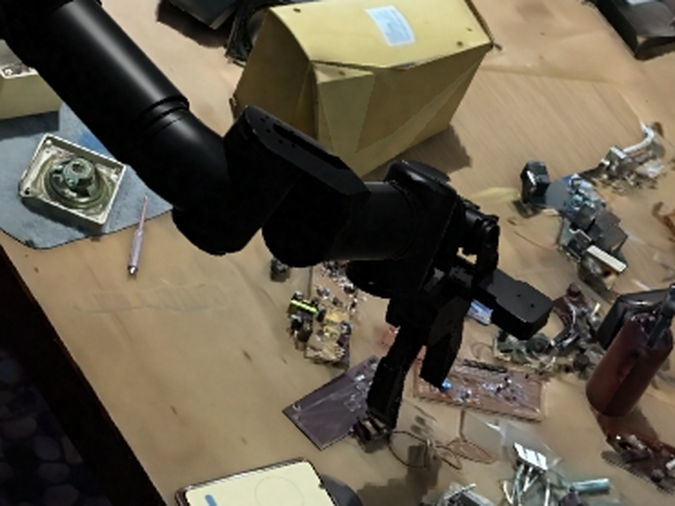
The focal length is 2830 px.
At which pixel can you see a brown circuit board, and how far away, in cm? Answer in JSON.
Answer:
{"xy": [483, 388], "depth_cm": 315.6}

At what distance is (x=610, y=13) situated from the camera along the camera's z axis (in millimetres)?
3621

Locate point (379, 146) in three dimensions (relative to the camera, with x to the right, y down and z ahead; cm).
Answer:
(4.9, -12.4, 328.6)

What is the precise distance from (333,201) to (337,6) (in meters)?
0.698

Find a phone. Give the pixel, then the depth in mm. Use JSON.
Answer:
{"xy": [237, 505], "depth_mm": 2938}

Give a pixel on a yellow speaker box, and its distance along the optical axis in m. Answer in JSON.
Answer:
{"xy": [406, 77], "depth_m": 3.239}

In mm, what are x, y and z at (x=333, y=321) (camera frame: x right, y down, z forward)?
(-4, 76, 3144)

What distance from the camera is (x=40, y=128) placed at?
3.191 m

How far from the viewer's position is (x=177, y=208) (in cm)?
256.6

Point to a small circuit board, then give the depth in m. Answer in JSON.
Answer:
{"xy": [332, 344], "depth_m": 3.122}

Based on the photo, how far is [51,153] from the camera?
3.164 m

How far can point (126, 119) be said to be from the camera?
8.329 feet

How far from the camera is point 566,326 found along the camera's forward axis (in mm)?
3245

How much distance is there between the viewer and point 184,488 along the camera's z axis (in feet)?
9.615

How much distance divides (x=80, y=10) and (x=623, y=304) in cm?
87.9

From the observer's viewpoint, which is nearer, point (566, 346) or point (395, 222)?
point (395, 222)

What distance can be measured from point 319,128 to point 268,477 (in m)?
0.452

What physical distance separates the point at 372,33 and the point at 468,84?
17.3 cm

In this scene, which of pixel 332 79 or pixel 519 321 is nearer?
pixel 519 321

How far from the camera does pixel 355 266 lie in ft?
9.077
